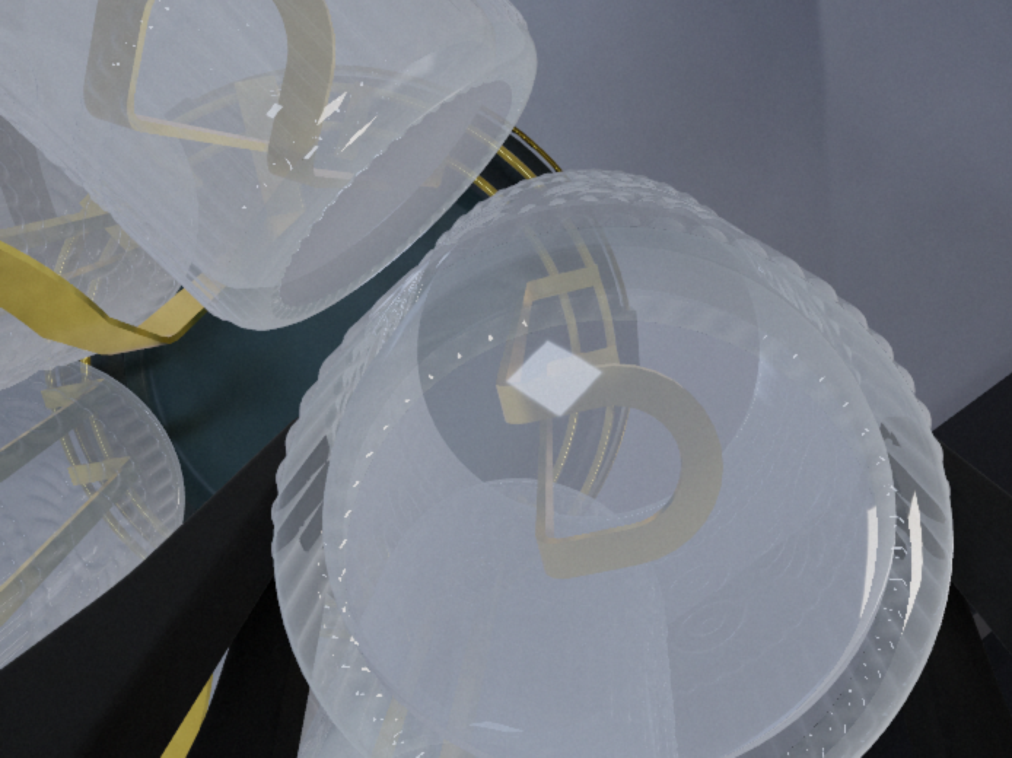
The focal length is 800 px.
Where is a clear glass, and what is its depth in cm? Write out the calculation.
Pixel: (495, 470)
Endpoints: (281, 462), (941, 462)
Size in pixels = 941 - 281 = 660 px
True size ≈ 6.3 cm
Distance from the camera = focal length × true size / size in pixels = 800 × 6.3 / 660 = 7.6 cm
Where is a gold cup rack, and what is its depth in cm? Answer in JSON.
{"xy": [25, 296], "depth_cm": 12.6}
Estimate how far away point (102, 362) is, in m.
0.271
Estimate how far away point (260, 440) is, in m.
0.284
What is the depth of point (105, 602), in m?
0.067
